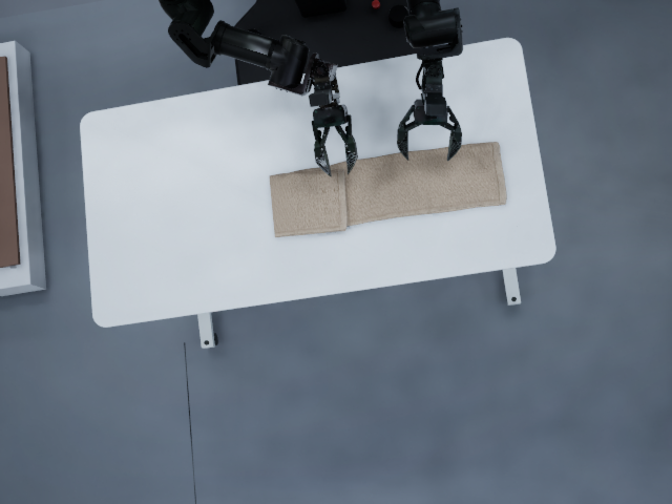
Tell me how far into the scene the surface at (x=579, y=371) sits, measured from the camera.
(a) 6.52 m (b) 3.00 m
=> b
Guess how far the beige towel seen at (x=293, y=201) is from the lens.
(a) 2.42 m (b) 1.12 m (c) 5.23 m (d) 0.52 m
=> a
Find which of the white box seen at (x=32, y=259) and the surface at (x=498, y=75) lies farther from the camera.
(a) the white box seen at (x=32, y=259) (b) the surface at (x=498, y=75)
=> a
